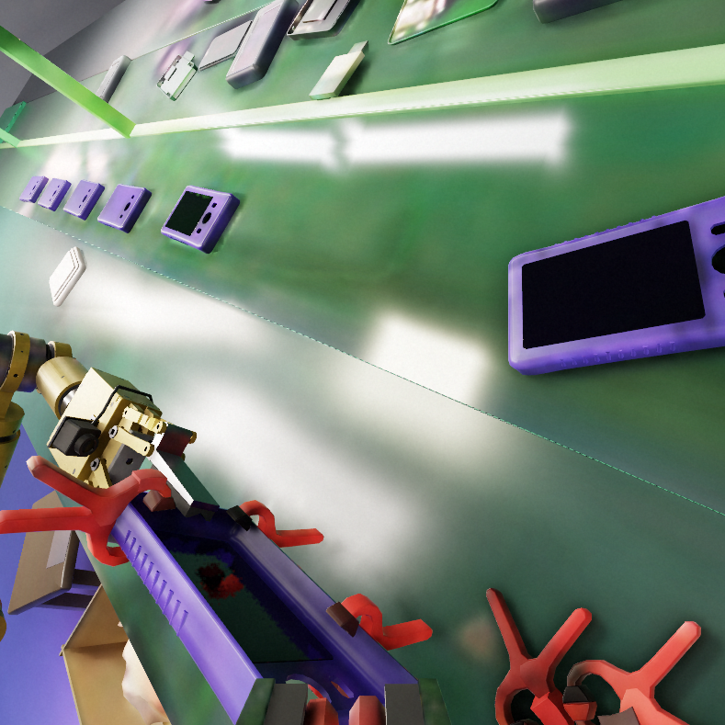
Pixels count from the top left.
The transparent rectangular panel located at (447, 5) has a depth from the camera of 73 cm.
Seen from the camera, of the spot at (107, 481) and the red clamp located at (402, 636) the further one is the spot at (107, 481).
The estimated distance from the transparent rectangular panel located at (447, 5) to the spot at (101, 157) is 129 cm.
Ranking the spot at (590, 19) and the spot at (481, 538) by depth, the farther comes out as the spot at (590, 19).
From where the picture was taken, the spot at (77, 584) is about 137 cm away.
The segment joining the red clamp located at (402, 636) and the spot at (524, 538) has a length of 12 cm.
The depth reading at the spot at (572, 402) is 41 cm.
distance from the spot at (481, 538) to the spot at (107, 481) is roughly 29 cm
